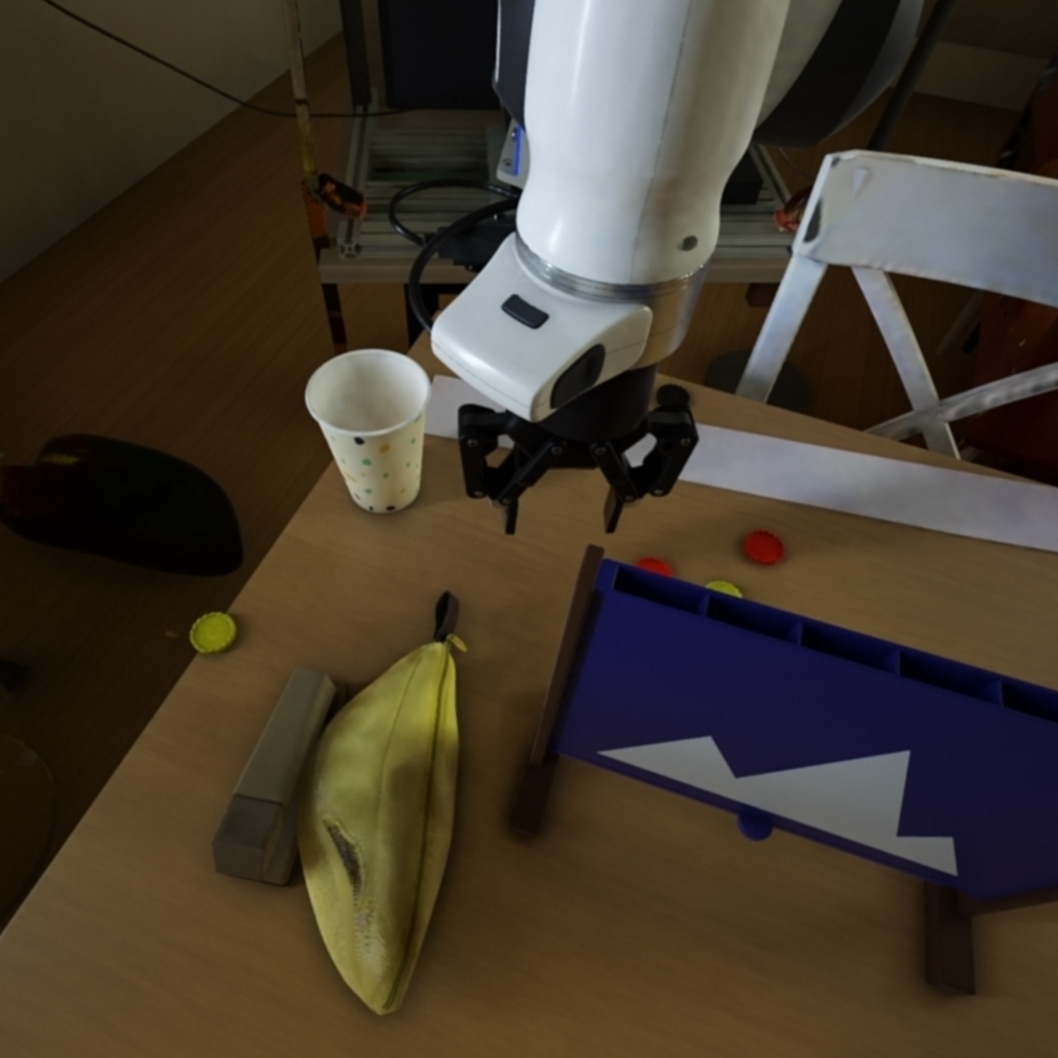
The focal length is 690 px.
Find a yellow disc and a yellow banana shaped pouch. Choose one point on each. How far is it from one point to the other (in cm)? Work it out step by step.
Yellow disc: at (214, 626), depth ≈ 51.3 cm
Yellow banana shaped pouch: at (382, 803), depth ≈ 40.1 cm
Gap across the image ≈ 16.8 cm
Depth gap = 51.3 - 40.1 = 11.2 cm
Total distance = √(gap across the image² + depth gap²) = √(16.8² + 11.2²) = 20.2 cm
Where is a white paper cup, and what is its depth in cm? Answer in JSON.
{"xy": [364, 439], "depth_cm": 49.0}
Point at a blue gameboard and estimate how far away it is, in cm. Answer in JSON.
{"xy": [759, 736], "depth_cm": 31.6}
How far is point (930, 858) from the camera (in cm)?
36.1
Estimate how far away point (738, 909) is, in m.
0.419
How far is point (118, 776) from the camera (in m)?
0.454
